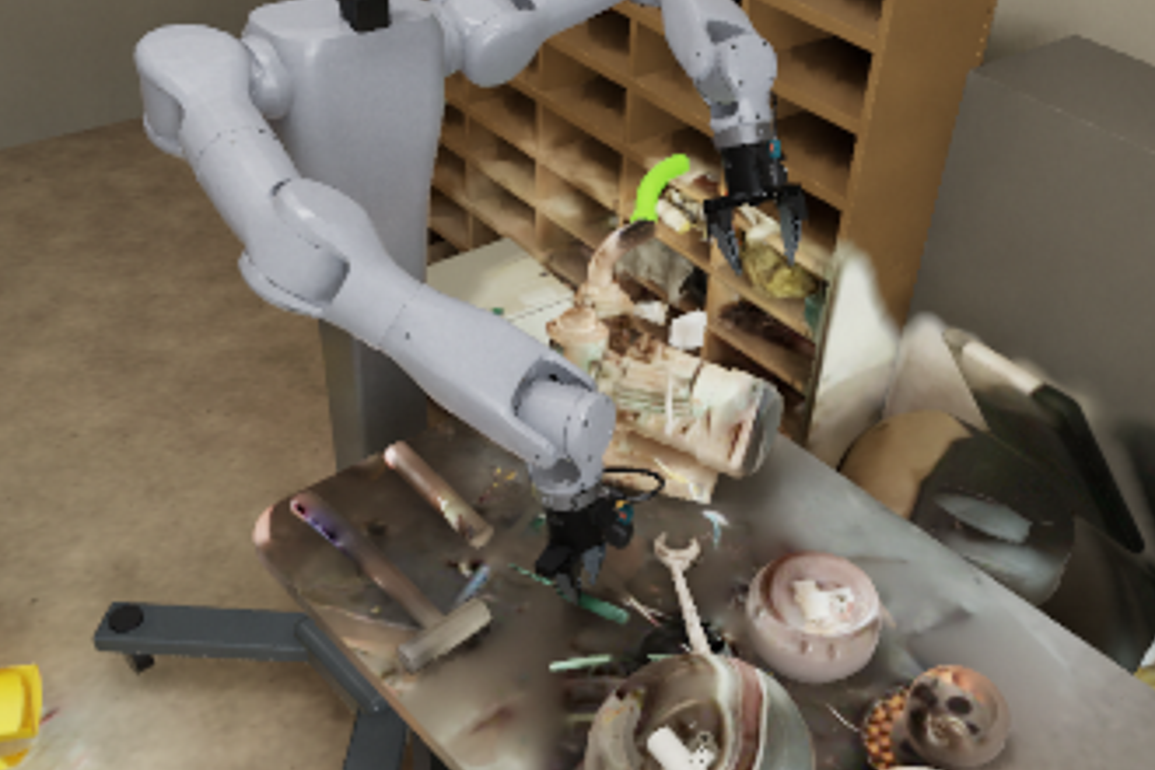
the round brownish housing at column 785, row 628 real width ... 0.15 meters.
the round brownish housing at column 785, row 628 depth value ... 1.27 meters.
